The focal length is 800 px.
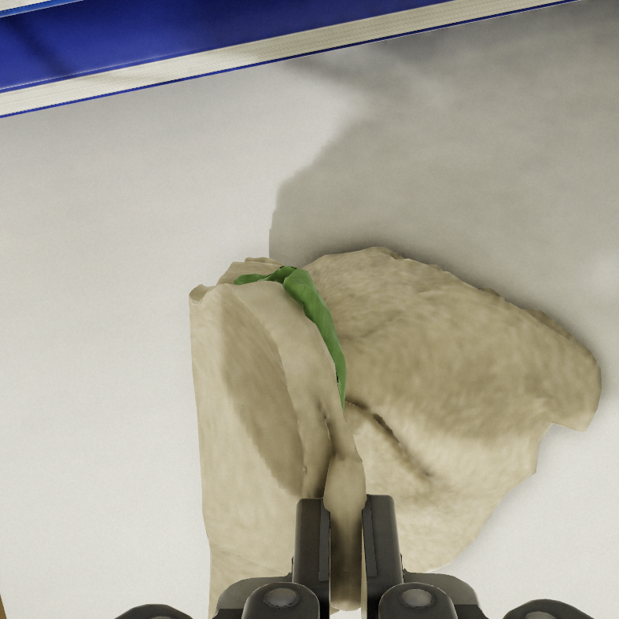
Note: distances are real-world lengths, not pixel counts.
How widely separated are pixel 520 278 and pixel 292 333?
5.19 inches

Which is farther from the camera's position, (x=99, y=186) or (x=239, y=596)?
(x=99, y=186)

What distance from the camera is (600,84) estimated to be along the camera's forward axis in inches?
10.58

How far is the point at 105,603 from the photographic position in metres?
0.287

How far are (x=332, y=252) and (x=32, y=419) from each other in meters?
0.120

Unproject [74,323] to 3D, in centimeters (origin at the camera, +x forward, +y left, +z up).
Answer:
(27.9, 8.2, -0.5)

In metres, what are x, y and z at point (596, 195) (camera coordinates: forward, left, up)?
(0.272, -0.099, 0.039)

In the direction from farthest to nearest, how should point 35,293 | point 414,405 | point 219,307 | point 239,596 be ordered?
point 35,293
point 414,405
point 219,307
point 239,596

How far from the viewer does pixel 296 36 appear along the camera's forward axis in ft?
0.672

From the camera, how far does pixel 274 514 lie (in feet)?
0.610

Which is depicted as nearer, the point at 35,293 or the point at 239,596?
the point at 239,596

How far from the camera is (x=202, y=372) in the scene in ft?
0.661

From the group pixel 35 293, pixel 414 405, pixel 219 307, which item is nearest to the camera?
pixel 219 307

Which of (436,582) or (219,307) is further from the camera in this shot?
(219,307)

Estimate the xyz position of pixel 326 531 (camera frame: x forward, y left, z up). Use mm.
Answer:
(152, -3, -42)

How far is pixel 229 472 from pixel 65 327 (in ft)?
0.364

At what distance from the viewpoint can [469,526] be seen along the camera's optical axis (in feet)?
0.896

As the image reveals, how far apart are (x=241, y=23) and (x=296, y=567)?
0.130m

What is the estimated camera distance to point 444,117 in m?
0.271

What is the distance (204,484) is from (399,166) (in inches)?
5.03

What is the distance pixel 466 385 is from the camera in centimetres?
25.3

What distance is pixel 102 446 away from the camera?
28.2 cm

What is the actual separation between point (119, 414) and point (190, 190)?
0.082m
